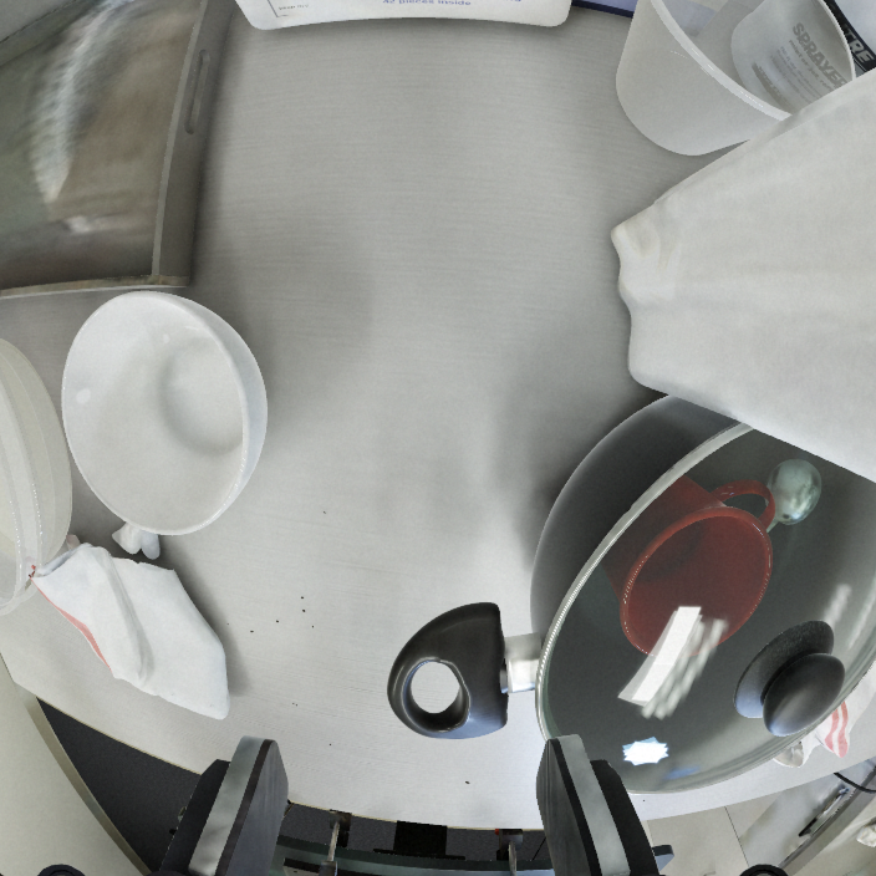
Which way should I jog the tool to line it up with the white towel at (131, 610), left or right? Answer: Left.
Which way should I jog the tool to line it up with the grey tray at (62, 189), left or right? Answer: Left.
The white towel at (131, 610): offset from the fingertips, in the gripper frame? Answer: 9.3 inches left, 4.6 inches down, 8.4 inches forward.
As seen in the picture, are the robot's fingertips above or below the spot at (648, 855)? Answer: Above.
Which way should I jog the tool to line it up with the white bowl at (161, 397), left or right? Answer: Left.
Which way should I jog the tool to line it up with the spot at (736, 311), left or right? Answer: Right.
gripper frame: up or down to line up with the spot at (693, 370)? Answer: Up.
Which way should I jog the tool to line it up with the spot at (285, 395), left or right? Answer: Left.
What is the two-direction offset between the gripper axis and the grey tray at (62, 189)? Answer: 10.9 inches left, 9.0 inches up.
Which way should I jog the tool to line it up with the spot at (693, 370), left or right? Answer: Right.
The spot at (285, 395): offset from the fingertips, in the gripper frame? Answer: 3.1 inches left, 2.3 inches up, 8.2 inches forward.
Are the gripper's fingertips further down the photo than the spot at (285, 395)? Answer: Yes.
